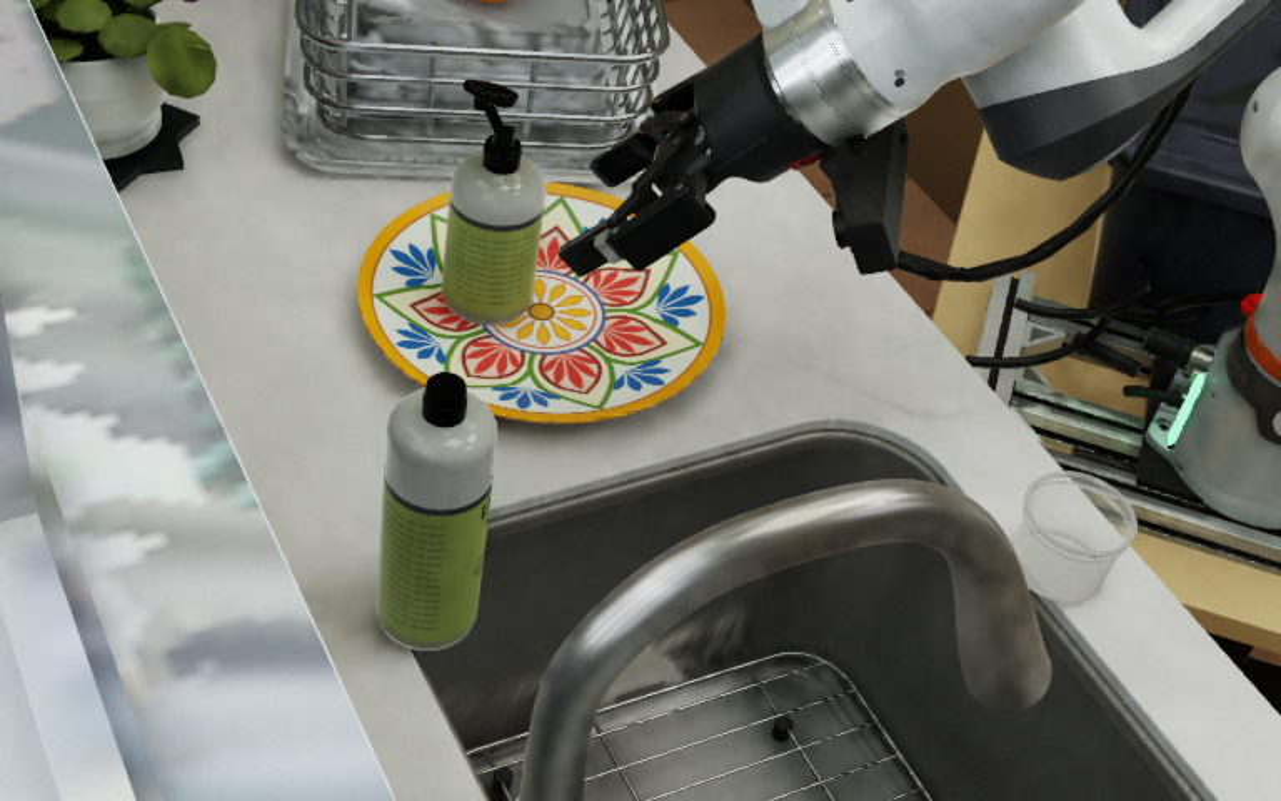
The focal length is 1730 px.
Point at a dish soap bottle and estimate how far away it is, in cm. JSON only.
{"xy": [462, 458], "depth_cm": 94.7}
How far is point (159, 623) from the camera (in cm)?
63.7
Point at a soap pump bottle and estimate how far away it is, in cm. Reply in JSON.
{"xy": [512, 229], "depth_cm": 121.4}
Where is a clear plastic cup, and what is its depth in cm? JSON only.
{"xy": [1073, 509], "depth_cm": 118.5}
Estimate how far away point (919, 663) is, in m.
1.319
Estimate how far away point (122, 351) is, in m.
0.738
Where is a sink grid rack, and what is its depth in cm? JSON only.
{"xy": [783, 726], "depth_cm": 134.5}
